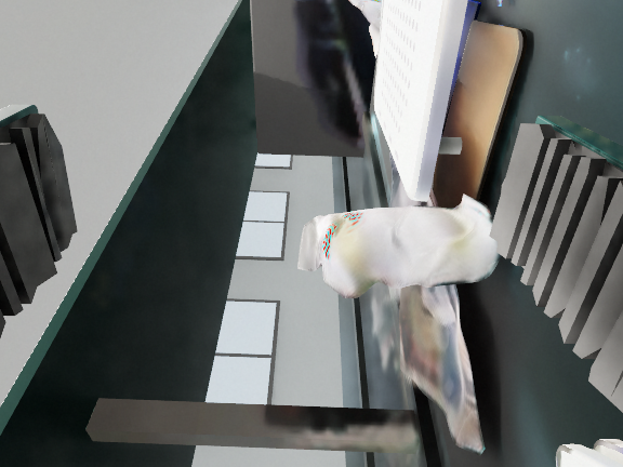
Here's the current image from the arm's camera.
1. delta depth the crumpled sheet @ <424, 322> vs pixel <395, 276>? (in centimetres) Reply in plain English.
Close to 19.0 centimetres.
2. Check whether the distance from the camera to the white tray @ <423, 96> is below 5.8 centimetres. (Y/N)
N
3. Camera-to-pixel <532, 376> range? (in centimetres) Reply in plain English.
41.1 centimetres or so.
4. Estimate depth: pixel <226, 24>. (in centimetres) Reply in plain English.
Depth: 177.7 centimetres.
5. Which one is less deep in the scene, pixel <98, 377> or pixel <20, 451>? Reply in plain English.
That's pixel <20, 451>.
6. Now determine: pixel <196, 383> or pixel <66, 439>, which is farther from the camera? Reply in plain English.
Pixel <196, 383>.
